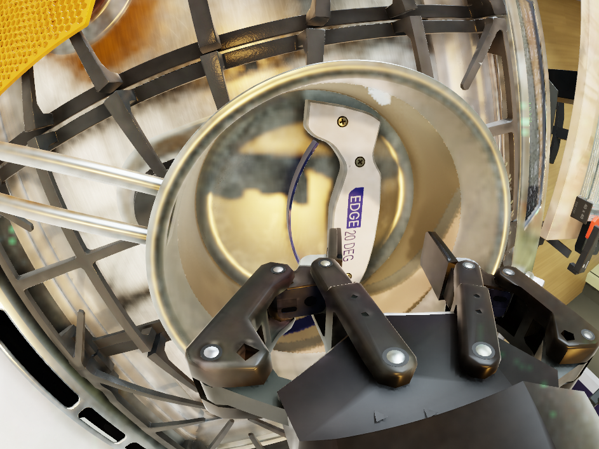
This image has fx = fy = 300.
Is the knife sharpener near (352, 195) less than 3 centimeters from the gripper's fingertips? no
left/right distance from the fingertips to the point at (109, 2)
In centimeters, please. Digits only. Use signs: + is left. 22.0
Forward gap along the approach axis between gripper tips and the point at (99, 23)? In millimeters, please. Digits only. 69
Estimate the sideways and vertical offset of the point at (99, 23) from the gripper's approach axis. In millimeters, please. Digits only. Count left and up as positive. (233, 175)
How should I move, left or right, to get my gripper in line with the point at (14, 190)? left
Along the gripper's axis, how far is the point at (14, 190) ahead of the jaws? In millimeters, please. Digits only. 26
